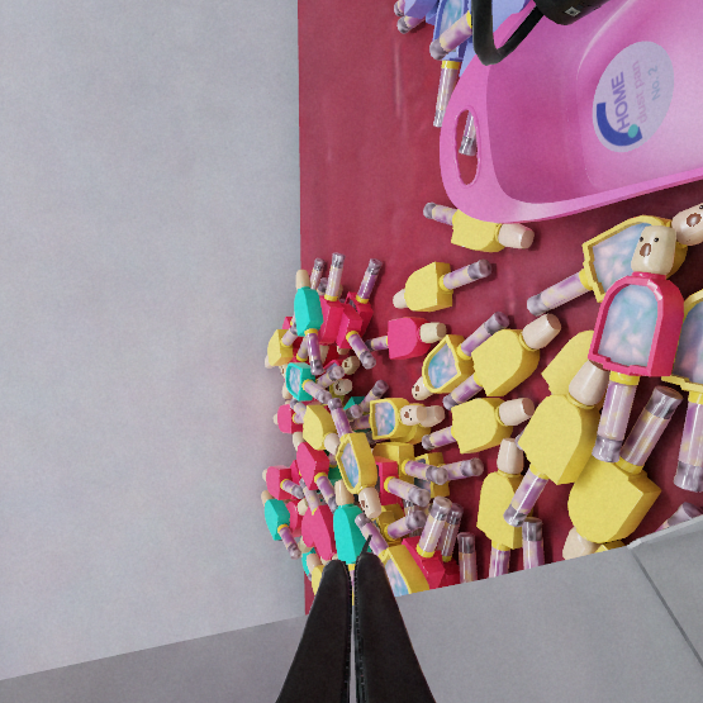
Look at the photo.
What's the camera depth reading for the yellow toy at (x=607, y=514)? 44.2 centimetres
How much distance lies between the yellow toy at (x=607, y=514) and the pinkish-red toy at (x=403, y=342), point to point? 35.8 centimetres
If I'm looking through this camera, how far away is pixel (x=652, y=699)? 19.7 centimetres
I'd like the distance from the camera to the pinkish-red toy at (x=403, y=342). 73.0 centimetres
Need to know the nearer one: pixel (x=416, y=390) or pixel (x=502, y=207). Pixel (x=502, y=207)
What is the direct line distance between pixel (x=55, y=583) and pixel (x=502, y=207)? 94.9 centimetres
